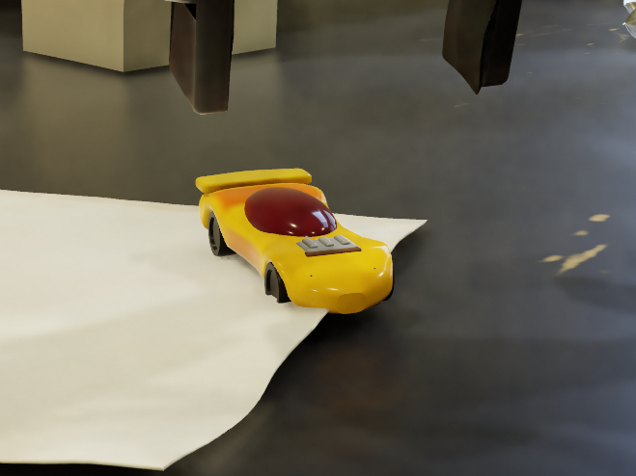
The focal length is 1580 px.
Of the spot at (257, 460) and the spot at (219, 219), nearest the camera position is the spot at (257, 460).
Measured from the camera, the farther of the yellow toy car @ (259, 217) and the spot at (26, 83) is the spot at (26, 83).
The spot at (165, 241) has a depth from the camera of 39.2 cm.
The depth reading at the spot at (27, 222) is 40.9 cm.
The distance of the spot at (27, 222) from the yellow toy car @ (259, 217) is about 8.2 cm.
